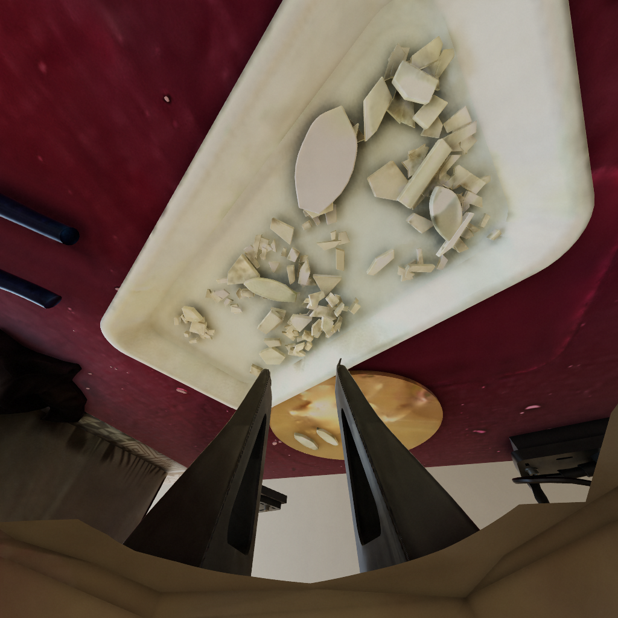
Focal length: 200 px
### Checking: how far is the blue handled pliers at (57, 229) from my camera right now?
113 millimetres

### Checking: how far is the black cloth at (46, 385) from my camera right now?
208 millimetres

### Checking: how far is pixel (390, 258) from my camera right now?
120 millimetres

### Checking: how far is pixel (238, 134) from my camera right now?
80 millimetres

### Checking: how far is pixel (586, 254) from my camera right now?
122 millimetres

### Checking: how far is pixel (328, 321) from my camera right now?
139 millimetres

